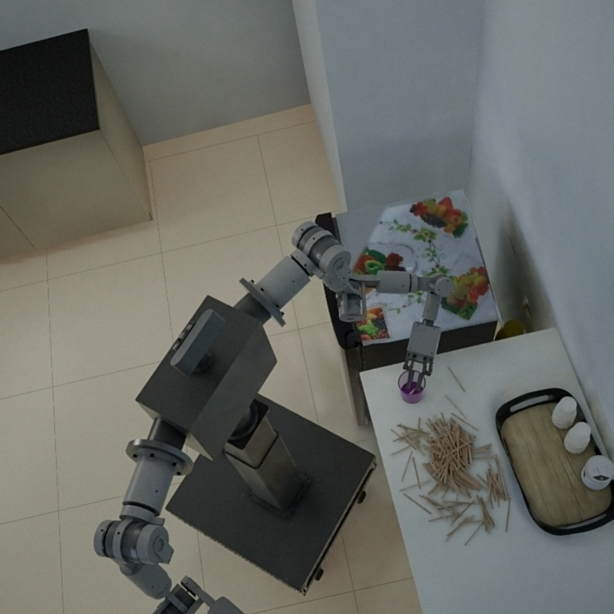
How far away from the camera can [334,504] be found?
298.9 centimetres

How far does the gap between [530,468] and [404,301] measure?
696mm

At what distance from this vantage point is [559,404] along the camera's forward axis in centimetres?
251.9

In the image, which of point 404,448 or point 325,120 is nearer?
point 404,448

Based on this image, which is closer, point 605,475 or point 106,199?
point 605,475

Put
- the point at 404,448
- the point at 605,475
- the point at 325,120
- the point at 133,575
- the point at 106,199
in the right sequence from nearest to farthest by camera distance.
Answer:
the point at 133,575 < the point at 605,475 < the point at 404,448 < the point at 325,120 < the point at 106,199

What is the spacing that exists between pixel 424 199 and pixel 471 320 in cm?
52.0

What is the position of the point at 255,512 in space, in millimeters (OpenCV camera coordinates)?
(-193, 766, 3015)

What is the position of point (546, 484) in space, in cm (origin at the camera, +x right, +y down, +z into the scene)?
(75.5, 56.1, 254.5)

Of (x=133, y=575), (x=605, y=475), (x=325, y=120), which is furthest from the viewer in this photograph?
(x=325, y=120)

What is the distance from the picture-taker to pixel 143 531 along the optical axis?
180.1 centimetres

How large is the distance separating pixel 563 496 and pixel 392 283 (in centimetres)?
85.8

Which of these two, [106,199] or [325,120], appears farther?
[106,199]

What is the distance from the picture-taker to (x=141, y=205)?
3.984 m

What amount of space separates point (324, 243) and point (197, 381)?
0.484 metres

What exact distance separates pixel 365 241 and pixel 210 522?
119.7 cm

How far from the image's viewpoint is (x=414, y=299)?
110.99 inches

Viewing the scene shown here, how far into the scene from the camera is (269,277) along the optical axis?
2088 mm

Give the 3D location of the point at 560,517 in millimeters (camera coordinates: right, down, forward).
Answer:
(785, 651, 2495)

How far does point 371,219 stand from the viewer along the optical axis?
298.3 cm

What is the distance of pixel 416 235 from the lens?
9.619 feet

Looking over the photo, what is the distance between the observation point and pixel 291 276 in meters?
2.078

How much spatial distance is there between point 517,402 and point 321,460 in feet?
2.661
